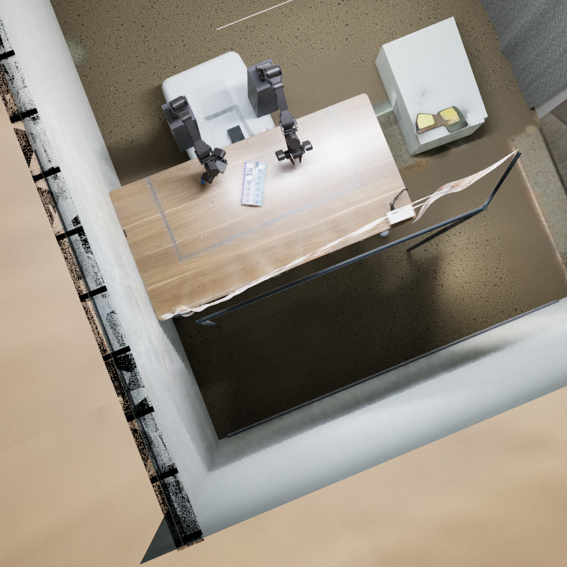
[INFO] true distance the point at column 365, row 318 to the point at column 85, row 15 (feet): 8.7
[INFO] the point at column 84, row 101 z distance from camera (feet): 15.3
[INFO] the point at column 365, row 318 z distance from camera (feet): 16.0
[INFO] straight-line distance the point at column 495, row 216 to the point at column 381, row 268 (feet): 2.7
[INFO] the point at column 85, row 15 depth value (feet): 16.3
